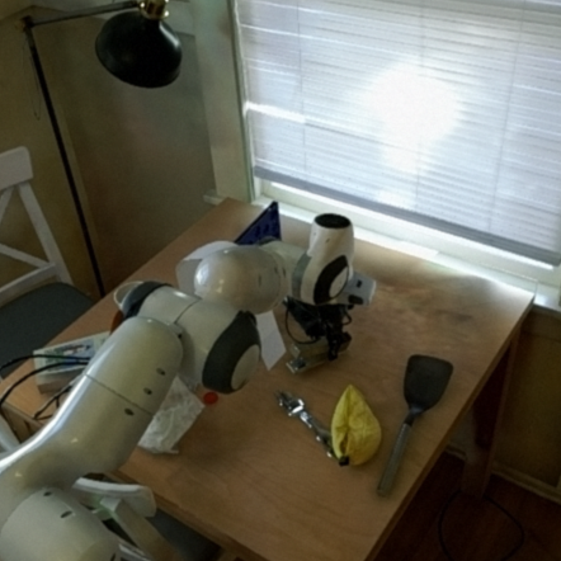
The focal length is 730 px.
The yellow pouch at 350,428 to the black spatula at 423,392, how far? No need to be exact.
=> Roughly 0.2 metres in a straight line.
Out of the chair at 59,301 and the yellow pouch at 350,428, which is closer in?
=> The yellow pouch is closer to the camera.
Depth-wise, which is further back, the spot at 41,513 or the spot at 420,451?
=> Looks like the spot at 420,451.
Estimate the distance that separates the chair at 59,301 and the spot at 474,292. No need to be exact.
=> approx 1.2 metres
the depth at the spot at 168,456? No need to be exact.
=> About 1.4 metres.
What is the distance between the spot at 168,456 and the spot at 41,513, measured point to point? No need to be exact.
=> I get 0.6 metres.
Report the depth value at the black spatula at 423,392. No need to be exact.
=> The camera is 1.5 metres from the black spatula at 423,392.
